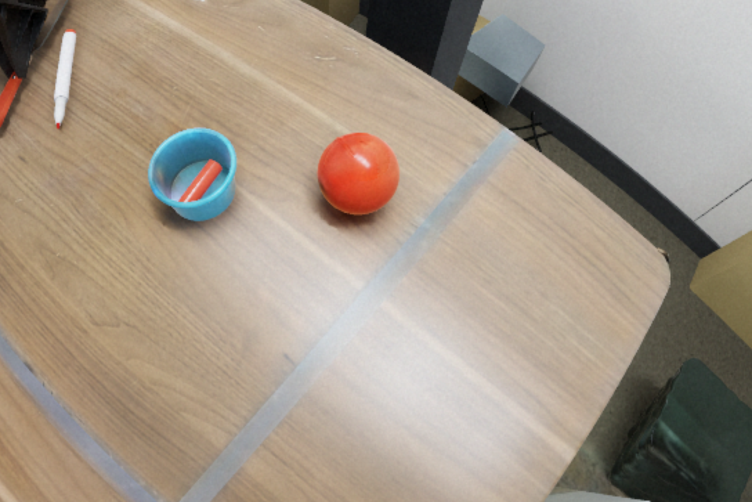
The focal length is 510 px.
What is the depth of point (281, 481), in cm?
36.7
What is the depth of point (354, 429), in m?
0.38
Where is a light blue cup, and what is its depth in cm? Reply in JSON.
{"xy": [196, 143], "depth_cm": 40.9}
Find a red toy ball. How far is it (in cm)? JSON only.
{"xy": [362, 180], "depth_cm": 37.1}
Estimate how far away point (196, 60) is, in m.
0.47
